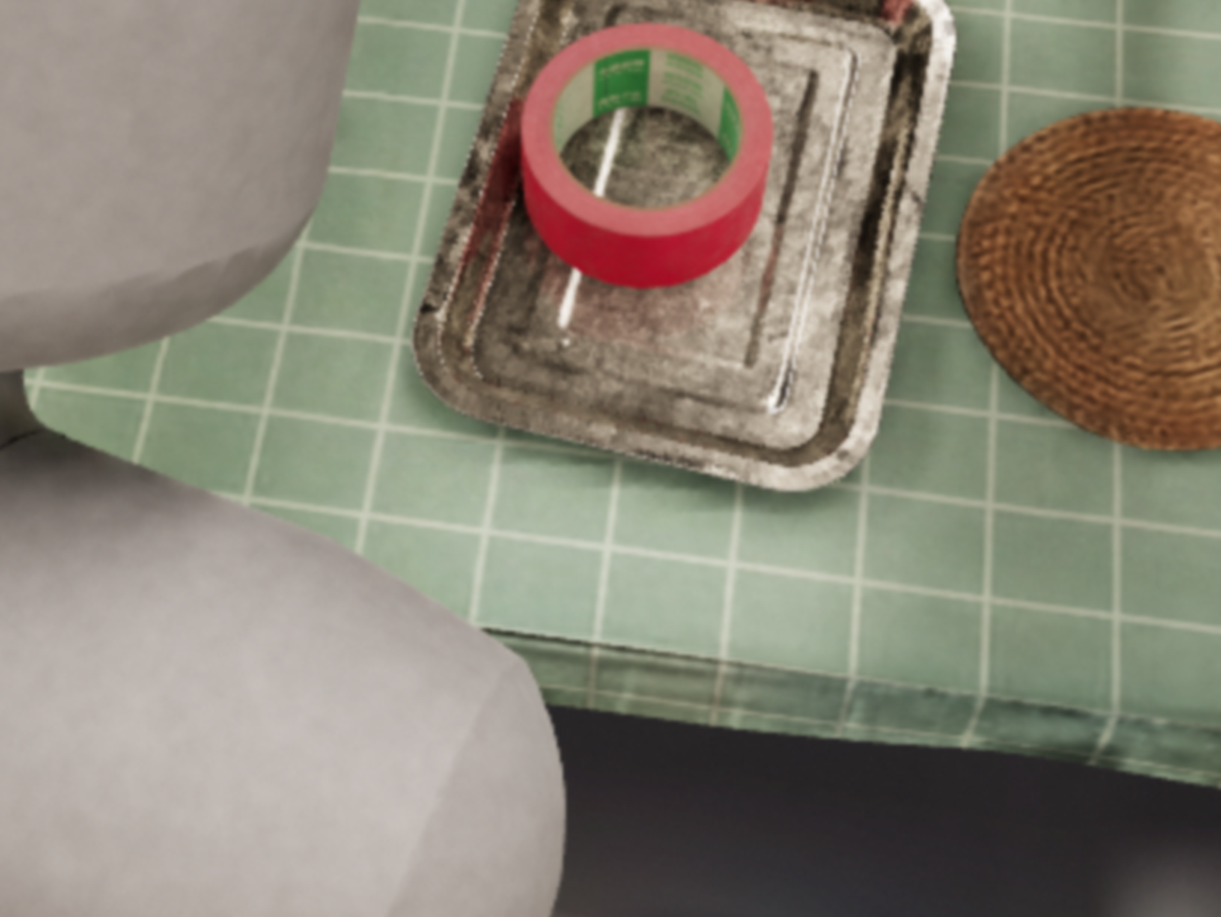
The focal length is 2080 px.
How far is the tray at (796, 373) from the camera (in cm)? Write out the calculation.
Actual size ≈ 18.7 cm
Edges: (470, 145), (916, 245)
Size in the image = √((916 − 470)² + (245 − 145)²) = 457 px
Distance = focal length × actual size ÷ size in the image = 2080 × 18.7 ÷ 457 = 85.1 cm
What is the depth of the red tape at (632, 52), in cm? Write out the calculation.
Actual size ≈ 11.0 cm
Edges: (647, 24), (647, 288)
Size in the image = 288 − 24 = 264 px
Distance = focal length × actual size ÷ size in the image = 2080 × 11.0 ÷ 264 = 86.7 cm
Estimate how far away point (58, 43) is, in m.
0.309
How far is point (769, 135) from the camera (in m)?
0.833
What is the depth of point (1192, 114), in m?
0.875
